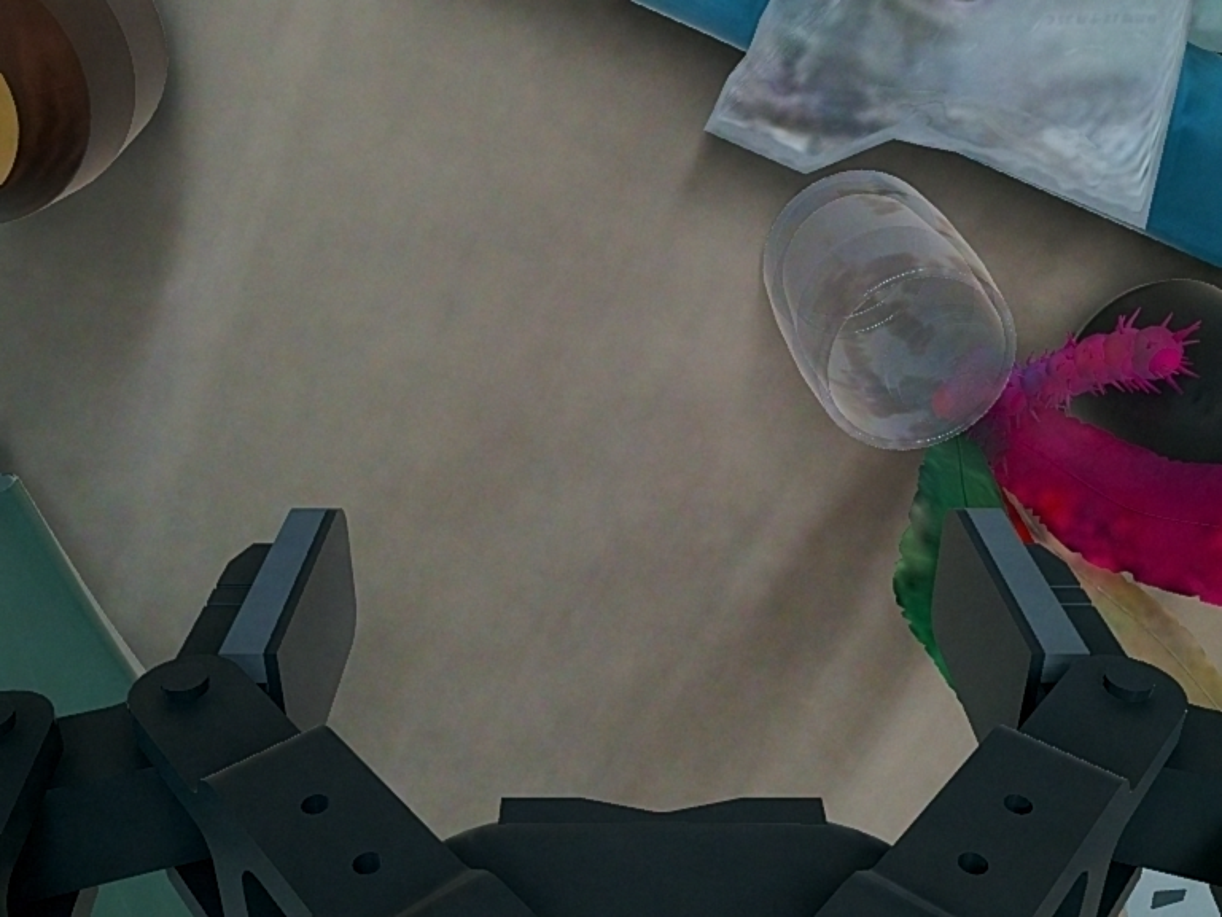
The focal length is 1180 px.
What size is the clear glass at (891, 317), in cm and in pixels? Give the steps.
Real size ≈ 8.0 cm
Opposite edges: (805, 188), (965, 429)
Size in the image = sqrt((965 - 805)^2 + (429 - 188)^2) = 289 px
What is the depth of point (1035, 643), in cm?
13.5
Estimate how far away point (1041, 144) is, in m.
0.276
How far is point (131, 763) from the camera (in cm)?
12.3
